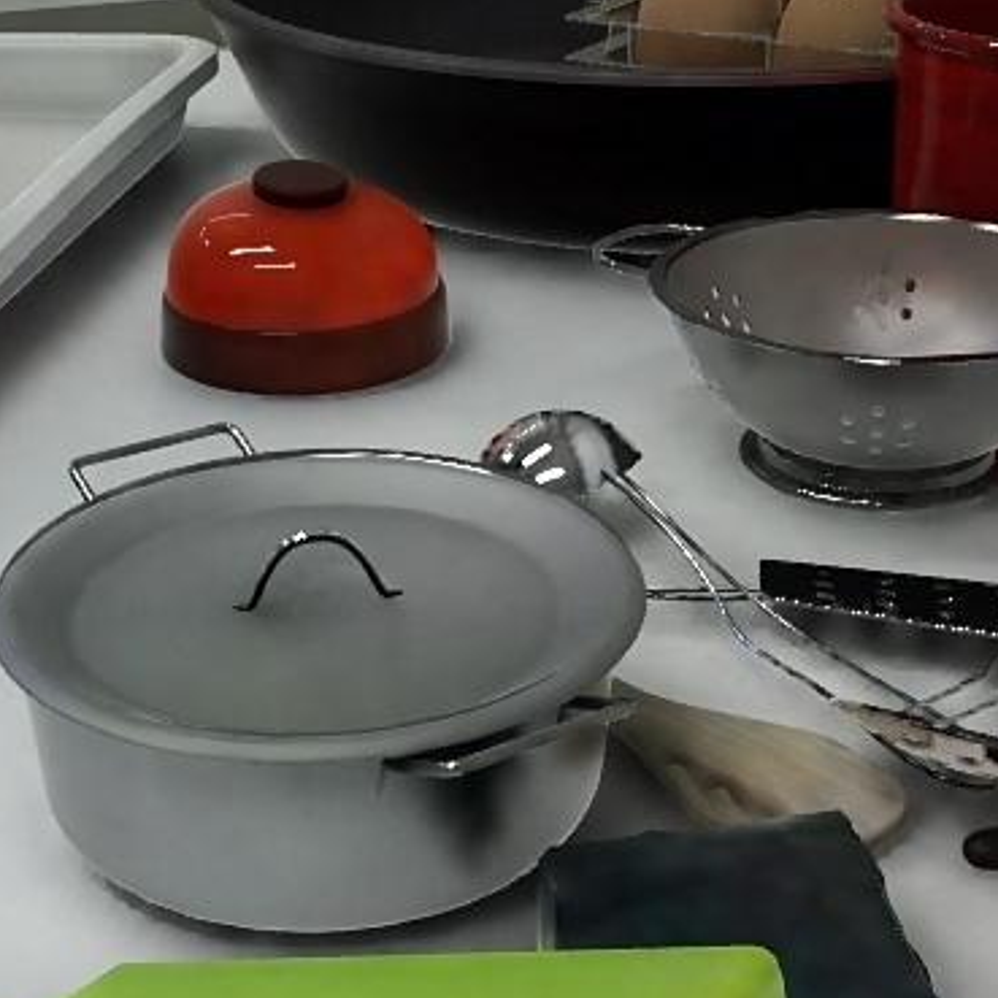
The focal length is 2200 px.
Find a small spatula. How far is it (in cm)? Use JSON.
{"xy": [888, 596], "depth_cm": 39.3}
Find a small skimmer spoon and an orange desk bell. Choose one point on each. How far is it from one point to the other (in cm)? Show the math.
Small skimmer spoon: pixel (975, 750), depth ≈ 31.8 cm
Orange desk bell: pixel (336, 320), depth ≈ 50.5 cm
Offset in the image plane ≈ 12.0 cm
Depth offset = 50.5 - 31.8 = 18.7 cm
Total distance = √(offset in the image plane² + depth offset²) = √(12.0² + 18.7²) = 22.2 cm
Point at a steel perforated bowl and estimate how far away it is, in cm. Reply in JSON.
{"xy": [818, 382], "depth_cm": 42.0}
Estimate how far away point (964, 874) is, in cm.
32.8
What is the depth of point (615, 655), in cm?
31.2
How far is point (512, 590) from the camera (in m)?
0.338
